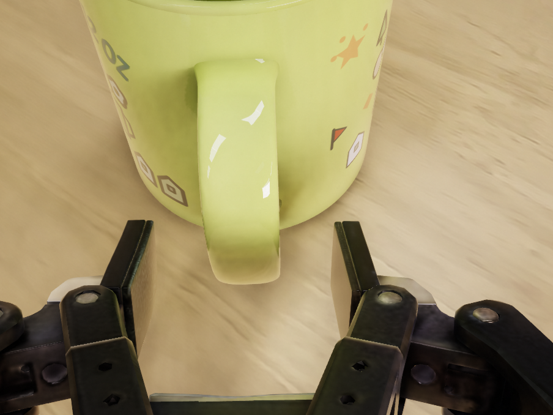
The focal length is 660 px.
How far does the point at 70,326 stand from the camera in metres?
0.129

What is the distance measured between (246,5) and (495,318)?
8.1cm

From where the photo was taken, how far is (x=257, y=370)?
194mm

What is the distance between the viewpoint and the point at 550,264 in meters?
0.211

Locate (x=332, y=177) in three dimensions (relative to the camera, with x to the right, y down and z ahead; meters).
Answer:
(0.017, -0.009, 0.207)

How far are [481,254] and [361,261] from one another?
7.0cm

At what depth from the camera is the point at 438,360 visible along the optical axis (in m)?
0.136

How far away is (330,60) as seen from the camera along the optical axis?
0.159 meters

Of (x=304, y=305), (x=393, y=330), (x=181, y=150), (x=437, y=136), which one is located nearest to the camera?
(x=393, y=330)

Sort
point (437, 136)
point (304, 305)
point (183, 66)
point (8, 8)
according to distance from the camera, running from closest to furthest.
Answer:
1. point (183, 66)
2. point (304, 305)
3. point (437, 136)
4. point (8, 8)

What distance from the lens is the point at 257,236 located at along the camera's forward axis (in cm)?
14.6

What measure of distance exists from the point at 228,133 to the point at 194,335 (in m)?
0.083

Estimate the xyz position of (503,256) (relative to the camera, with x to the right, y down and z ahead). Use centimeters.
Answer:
(7.2, 1.6, 21.3)

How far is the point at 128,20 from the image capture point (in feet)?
0.480

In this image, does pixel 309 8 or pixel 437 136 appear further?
pixel 437 136

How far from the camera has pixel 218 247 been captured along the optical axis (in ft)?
0.488

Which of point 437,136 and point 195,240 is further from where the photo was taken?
point 437,136

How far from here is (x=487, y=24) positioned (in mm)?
267

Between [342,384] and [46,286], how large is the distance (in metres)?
0.131

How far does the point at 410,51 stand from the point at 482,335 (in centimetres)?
15.8

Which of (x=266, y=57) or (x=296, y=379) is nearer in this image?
(x=266, y=57)

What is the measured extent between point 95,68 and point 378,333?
177mm

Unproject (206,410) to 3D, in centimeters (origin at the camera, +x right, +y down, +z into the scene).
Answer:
(-1.2, 3.5, 11.2)
